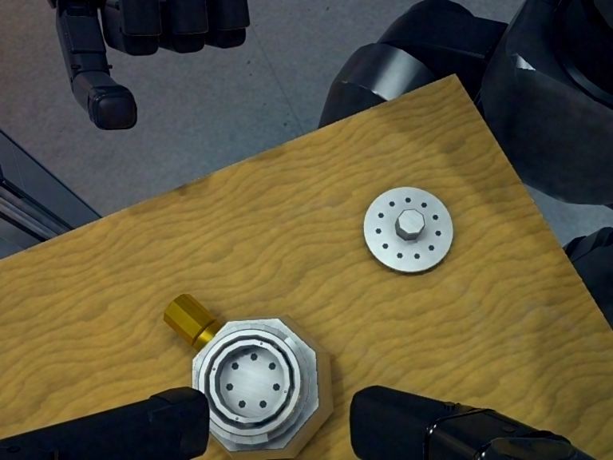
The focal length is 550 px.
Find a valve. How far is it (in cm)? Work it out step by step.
Pixel: (185, 316)
Edge pixels: (175, 331), (200, 304)
Span in pixels = √((200 - 175)² + (331 - 304)²) = 37 px
Real span ≈ 1.5 cm
Distance = focal length × real span / span in pixels = 550 × 1.5 / 37 = 22.3 cm
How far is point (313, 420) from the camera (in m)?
0.210
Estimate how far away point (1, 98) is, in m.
1.203
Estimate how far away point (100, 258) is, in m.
0.261
